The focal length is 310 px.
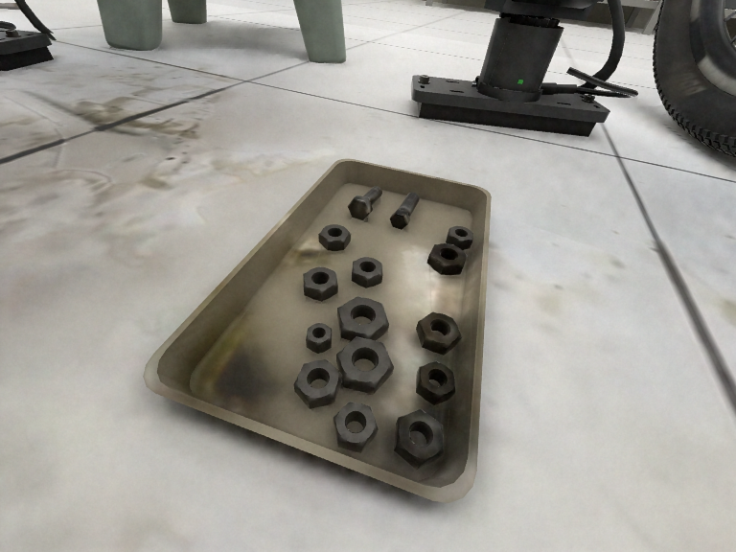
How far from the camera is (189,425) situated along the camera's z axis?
0.10 m

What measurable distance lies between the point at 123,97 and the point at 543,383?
416 millimetres

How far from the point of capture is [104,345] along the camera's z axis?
4.57 inches

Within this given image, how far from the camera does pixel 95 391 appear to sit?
0.342 ft

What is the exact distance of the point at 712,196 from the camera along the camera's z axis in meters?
0.25

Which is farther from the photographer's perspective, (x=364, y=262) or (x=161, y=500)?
(x=364, y=262)

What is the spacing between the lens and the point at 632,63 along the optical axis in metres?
0.73

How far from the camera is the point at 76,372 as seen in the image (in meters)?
0.11

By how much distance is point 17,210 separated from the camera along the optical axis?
16.8cm

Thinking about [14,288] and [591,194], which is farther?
[591,194]

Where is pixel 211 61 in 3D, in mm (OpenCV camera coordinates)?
(-215, -294, 431)

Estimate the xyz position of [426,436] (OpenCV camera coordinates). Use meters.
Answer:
(0.018, 0.050, 0.098)

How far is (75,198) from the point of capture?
180 mm

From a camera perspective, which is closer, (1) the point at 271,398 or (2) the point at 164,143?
(1) the point at 271,398

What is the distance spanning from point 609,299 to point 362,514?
0.15 metres

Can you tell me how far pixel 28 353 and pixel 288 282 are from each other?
0.308ft

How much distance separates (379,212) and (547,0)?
9.59 inches
